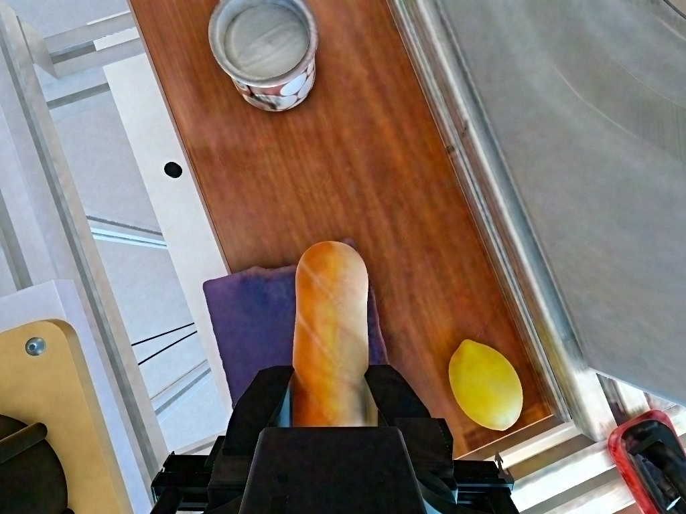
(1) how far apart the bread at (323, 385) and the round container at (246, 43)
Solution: about 20.8 centimeters
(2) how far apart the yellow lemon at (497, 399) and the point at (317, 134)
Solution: about 20.5 centimeters
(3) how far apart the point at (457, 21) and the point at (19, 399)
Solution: about 29.9 centimeters
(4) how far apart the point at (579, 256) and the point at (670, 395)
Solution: about 6.8 centimeters
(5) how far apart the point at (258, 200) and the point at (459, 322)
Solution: about 16.6 centimeters
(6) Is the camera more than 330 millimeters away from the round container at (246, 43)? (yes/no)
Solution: no
